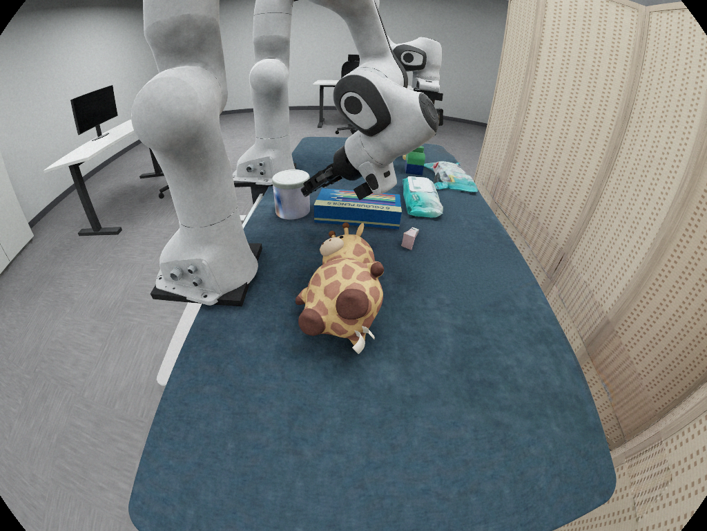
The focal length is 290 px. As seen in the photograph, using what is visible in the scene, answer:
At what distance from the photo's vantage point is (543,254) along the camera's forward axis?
1304mm

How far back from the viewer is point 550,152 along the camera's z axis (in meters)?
1.070

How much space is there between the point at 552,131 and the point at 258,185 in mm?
1277

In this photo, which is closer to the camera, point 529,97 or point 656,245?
point 656,245

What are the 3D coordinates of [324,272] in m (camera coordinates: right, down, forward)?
(-0.043, 0.011, 0.428)

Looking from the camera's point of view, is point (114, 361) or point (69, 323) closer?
point (114, 361)

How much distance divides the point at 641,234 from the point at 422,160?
850 millimetres

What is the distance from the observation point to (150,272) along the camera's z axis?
1.587 m

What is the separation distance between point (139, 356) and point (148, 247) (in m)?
0.991

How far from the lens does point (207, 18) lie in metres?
0.244

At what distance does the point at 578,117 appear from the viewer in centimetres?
88.1

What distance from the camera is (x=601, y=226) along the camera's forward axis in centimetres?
90.3

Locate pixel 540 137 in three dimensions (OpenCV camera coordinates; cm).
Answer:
(88.0, -60.4, 108.0)

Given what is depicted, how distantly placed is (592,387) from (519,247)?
83.5 cm

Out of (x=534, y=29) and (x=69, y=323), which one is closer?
(x=534, y=29)

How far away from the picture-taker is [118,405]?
91.1 cm

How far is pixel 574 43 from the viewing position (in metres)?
0.719
